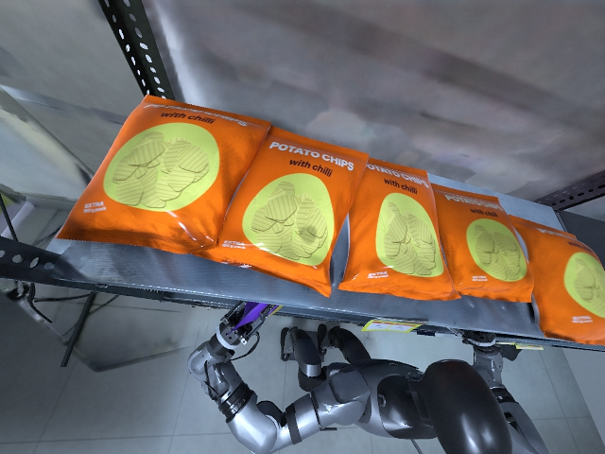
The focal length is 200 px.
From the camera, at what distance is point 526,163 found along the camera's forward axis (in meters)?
0.516

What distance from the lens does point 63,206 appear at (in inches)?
55.17

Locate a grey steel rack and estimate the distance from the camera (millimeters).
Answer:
(128, 32), 327 millimeters

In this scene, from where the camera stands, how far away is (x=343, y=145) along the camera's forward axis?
522mm

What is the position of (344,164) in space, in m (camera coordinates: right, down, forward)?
(0.074, -0.111, 0.344)

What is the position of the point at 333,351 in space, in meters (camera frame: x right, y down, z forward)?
(0.225, 0.909, 1.429)

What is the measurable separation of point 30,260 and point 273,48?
0.469 m

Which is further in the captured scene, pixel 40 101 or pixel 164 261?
pixel 40 101

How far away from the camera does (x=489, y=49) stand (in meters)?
0.323

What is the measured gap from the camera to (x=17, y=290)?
3.821 ft

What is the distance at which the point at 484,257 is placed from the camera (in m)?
0.379

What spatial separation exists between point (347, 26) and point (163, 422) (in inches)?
71.44

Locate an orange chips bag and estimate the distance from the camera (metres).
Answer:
(400, 250), 0.318 metres

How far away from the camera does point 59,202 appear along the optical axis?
1.404 meters

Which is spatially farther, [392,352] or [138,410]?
[392,352]

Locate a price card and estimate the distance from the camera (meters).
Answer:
[387, 325], 0.380 meters

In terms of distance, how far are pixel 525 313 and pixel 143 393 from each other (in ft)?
5.664

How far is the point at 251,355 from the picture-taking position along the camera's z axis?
130.6cm

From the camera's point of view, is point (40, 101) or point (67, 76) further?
point (40, 101)

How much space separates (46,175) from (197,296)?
1359 millimetres
